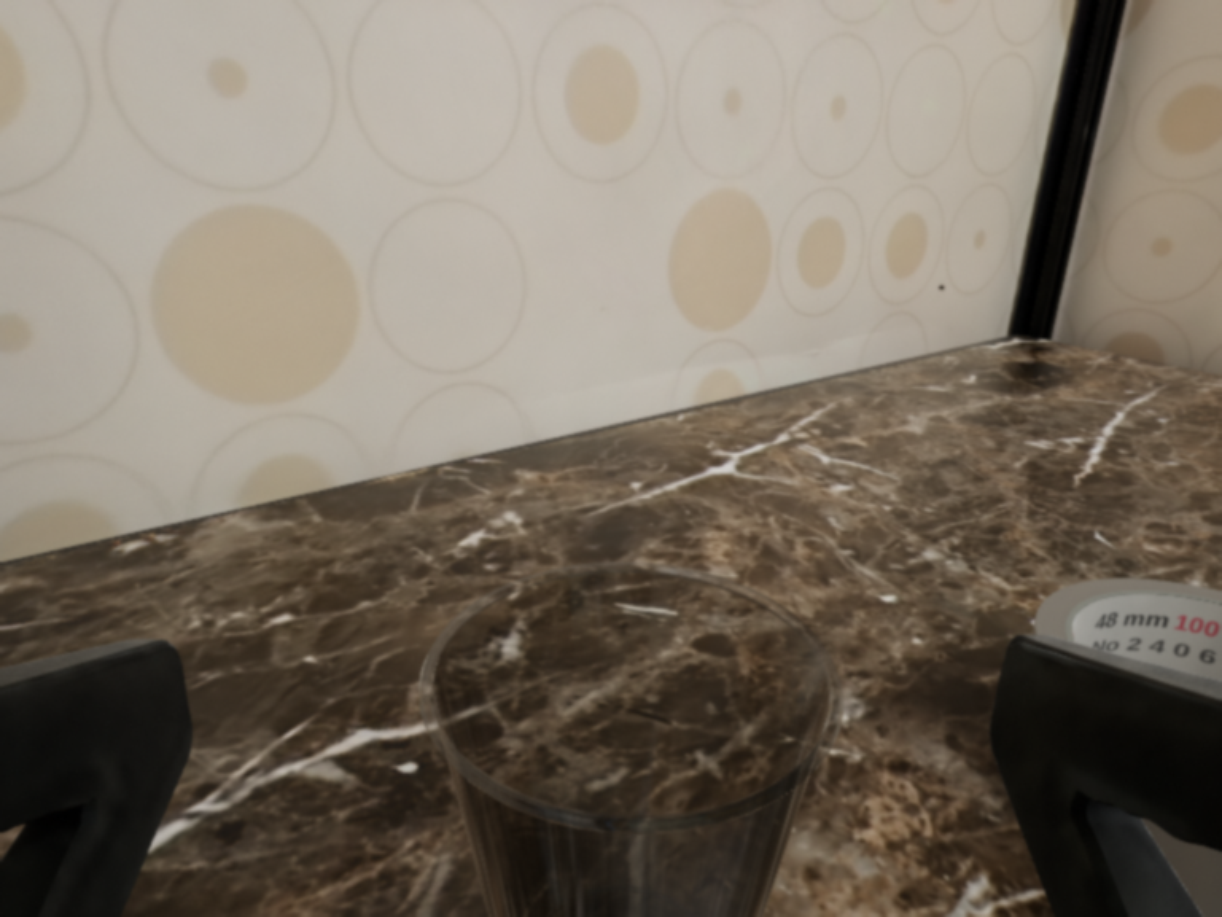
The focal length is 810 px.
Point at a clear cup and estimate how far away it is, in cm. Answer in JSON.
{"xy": [646, 807], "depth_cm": 20.2}
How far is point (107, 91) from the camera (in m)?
0.370
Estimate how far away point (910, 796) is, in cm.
24.0
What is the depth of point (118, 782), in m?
0.076
